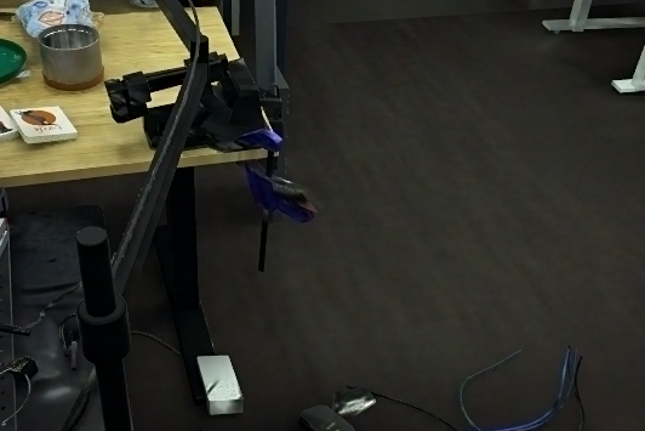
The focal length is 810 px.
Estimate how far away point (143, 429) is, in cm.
186.5
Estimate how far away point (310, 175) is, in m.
2.71
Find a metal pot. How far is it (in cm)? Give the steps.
Position in the image: (64, 71)
Endpoints: (41, 61), (101, 53)
Apparent size = √((101 - 41)² + (61 - 53)²) = 61 px
Actual size ≈ 11.2 cm
Distance = focal length · actual size / apparent size = 810 · 11.2 / 61 = 148.7 cm
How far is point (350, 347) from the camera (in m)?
2.12
